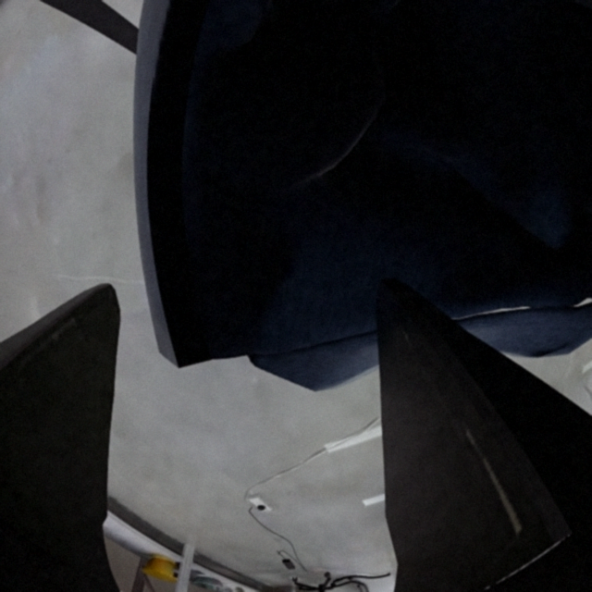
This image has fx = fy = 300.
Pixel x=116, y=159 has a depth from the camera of 713 millimetres.
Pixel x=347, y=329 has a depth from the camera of 116 millimetres.
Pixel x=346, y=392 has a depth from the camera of 1045 millimetres.
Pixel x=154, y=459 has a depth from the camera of 1226 millimetres.
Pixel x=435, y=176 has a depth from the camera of 145 millimetres.
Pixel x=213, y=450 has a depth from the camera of 1180 millimetres.
